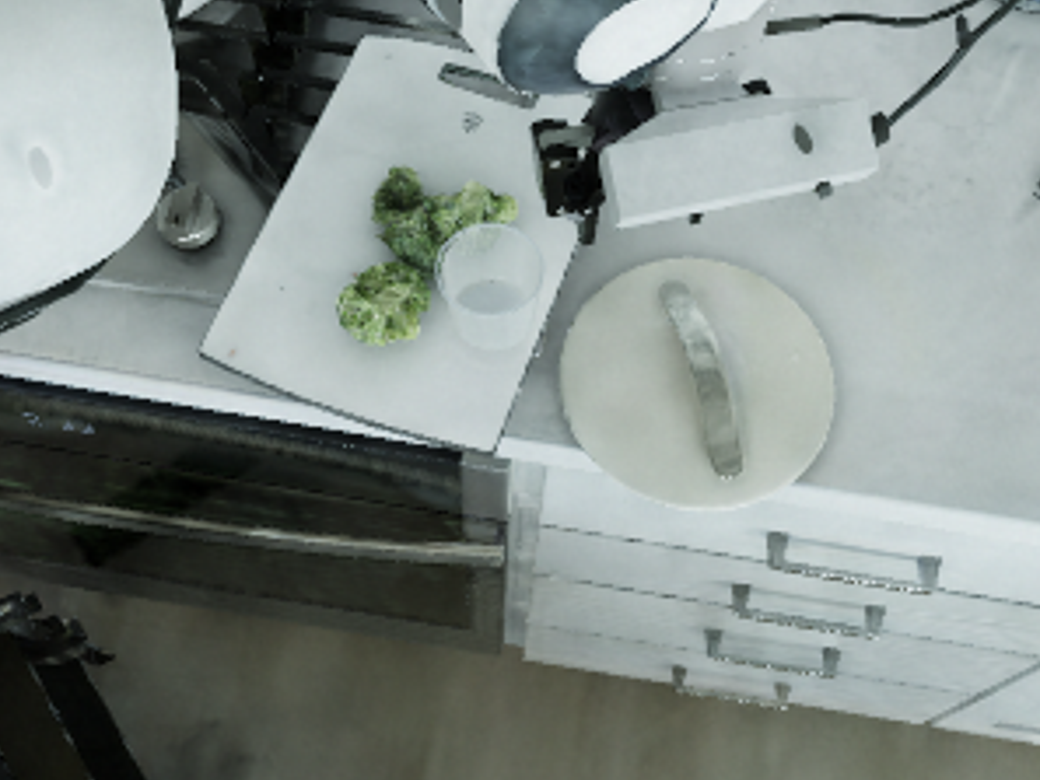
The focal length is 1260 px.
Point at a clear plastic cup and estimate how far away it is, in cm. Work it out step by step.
Pixel: (495, 320)
Edge pixels: (491, 223), (491, 348)
Size in pixels = 348 - 223 = 125 px
Real size ≈ 8.3 cm
Distance = focal length * real size / size in pixels = 1260 * 8.3 / 125 = 83.7 cm
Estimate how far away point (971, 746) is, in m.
1.768
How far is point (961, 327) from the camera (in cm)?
96.5
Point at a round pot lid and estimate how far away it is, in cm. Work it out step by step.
Pixel: (691, 414)
Edge pixels: (561, 384), (833, 384)
Size in pixels = 833 - 561 = 272 px
Real size ≈ 19.9 cm
Distance = focal length * real size / size in pixels = 1260 * 19.9 / 272 = 92.2 cm
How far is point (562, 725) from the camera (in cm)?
173.7
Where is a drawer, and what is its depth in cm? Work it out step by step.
Pixel: (653, 666)
Edge pixels: (525, 645), (941, 712)
Size in pixels = sqrt((941 - 525)^2 + (712 - 645)^2) = 421 px
Real size ≈ 52.9 cm
Distance = focal length * real size / size in pixels = 1260 * 52.9 / 421 = 158.3 cm
